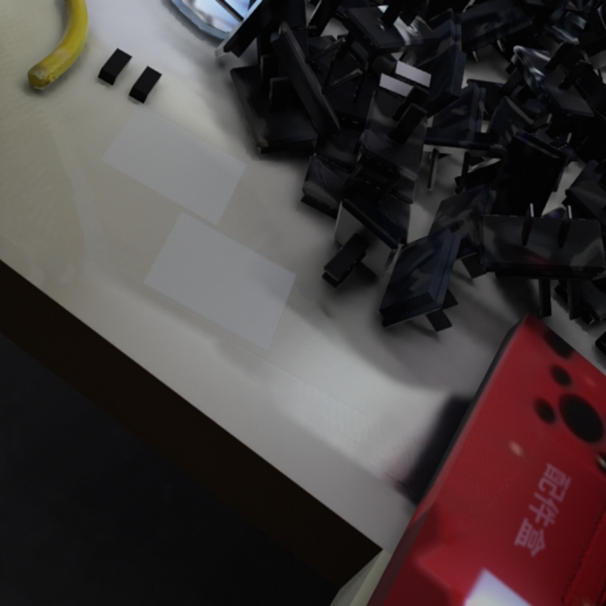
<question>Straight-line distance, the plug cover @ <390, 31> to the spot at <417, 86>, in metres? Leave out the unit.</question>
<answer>0.063</answer>
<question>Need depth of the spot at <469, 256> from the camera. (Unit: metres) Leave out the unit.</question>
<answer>0.368</answer>
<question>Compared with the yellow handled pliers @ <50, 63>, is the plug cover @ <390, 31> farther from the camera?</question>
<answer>yes</answer>
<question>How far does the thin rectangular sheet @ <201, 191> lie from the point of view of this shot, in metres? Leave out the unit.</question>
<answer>0.345</answer>
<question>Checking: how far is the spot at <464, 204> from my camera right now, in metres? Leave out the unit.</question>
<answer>0.389</answer>
